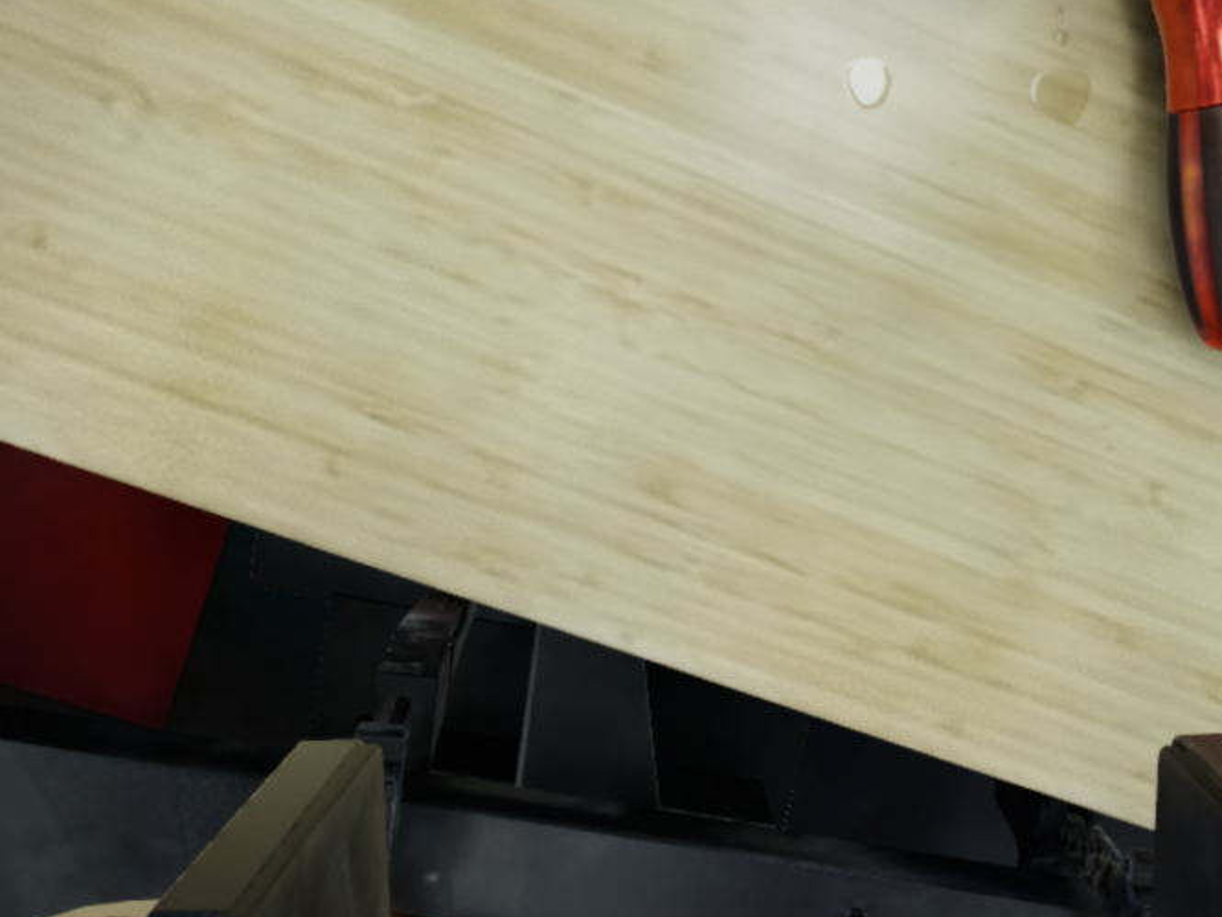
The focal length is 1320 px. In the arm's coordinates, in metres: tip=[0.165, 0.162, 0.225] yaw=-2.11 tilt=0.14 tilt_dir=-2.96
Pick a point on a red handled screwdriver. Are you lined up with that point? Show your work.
Red handled screwdriver: pixel (1213, 271)
Spot straight below the gripper: (643, 373)
Error right in the picture ≈ 0.161 m
Error up in the picture ≈ 0.031 m
Picture right, in the arm's axes = (cos(yaw), sin(yaw)) = (cos(-2.11), sin(-2.11)) = (-0.513, -0.858)
Picture up, in the arm's axes = (-sin(yaw), cos(yaw)) = (0.858, -0.513)
Move = error right × picture right + error up × picture up = 0.161 × (-0.513, -0.858) + 0.031 × (0.858, -0.513) = (-0.056, -0.154) m
Goal = tip + move = (0.165, 0.162) + (-0.056, -0.154) = (0.109, 0.008) m
Length of the move = √((-0.056)² + (-0.154)²) = 0.164 m
Lined up (within 0.02 m)? 0.164 ≥ 0.02, so no
